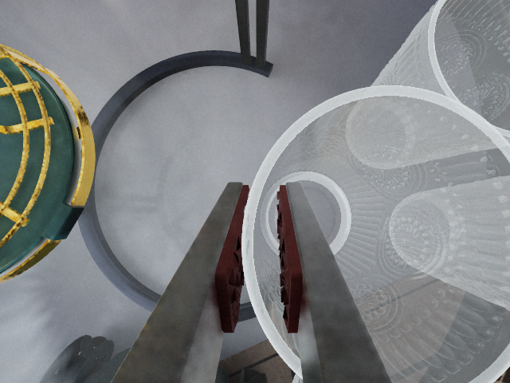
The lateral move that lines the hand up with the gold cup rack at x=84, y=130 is 14.4 centimetres to the left.
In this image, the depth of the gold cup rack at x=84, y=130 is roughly 15.3 centimetres.
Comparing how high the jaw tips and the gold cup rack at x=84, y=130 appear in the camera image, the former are lower.
